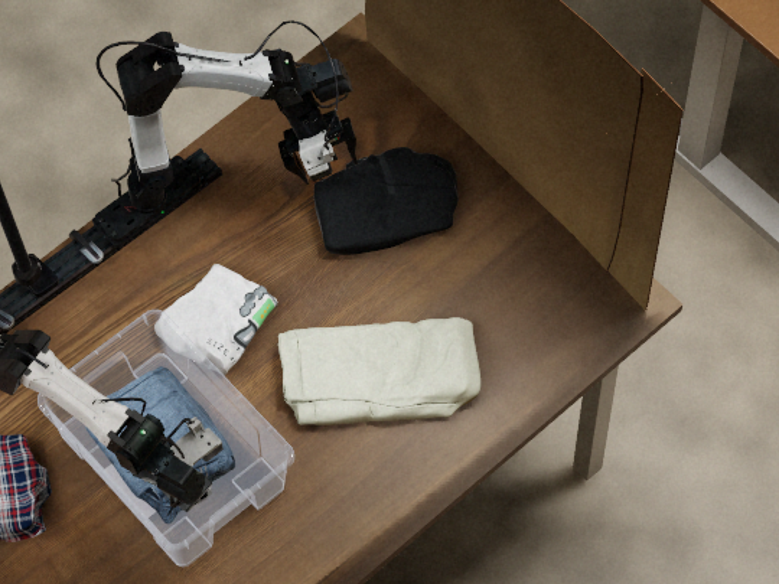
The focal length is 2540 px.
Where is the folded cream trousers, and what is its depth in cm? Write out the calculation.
Pixel: (394, 385)
Edges: (283, 379), (478, 365)
Size in the image = sqrt((478 - 283)^2 + (379 - 365)^2) = 196 px
True size: about 34.6 cm
Distance = focal length * true size / size in the image = 2540 * 34.6 / 196 = 448.4 cm
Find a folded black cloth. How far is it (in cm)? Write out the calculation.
Pixel: (387, 218)
Edges: (318, 219), (457, 179)
Size in the image = sqrt((457 - 318)^2 + (219 - 179)^2) = 145 px
True size: about 27.0 cm
Distance = focal length * true size / size in the image = 2540 * 27.0 / 145 = 473.0 cm
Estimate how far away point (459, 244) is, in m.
4.636
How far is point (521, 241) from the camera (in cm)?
463.7
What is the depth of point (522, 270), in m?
4.612
